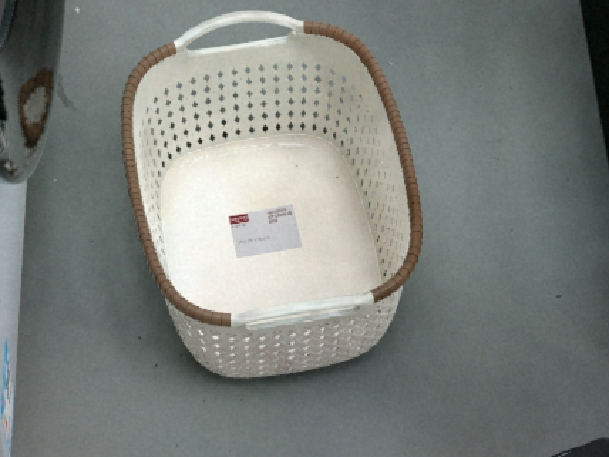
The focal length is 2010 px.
Question: What depth would a depth sensor at the camera report for the point at (585, 195)?
Options: 1.85 metres | 3.98 metres | 18.40 metres | 8.56 metres
Answer: 1.85 metres

Question: Is the point at (557, 222) less than 4 metres from the camera?
Options: Yes | No
Answer: Yes

Question: how far away is the laundry basket at (313, 266) from the camera in this shot
Options: 0.92 metres | 1.80 metres
Answer: 1.80 metres

Question: Depth check: which is nearer the camera, the point at (517, 29) or the point at (345, 303)?
Options: the point at (517, 29) | the point at (345, 303)
Answer: the point at (345, 303)

Question: Tell me the distance from the viewpoint to the point at (475, 6).
Options: 3.27 metres | 1.97 metres
Answer: 1.97 metres

Question: Camera-to-point at (512, 284) range?
Options: 1.06 metres | 1.80 metres | 0.62 metres | 3.07 metres
Answer: 1.80 metres

Question: How long would a straight line from the point at (441, 262) to the laundry basket at (313, 266) be?
Options: 0.07 metres | 0.12 metres
Answer: 0.12 metres

